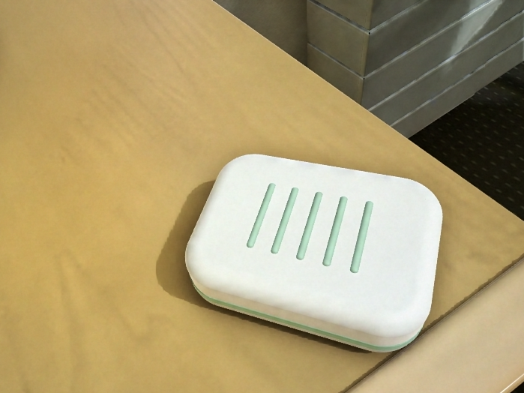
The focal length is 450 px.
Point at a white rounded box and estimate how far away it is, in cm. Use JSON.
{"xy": [381, 253], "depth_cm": 9.9}
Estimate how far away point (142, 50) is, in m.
0.191
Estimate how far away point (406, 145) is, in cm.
13.8
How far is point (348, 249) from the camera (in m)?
0.102
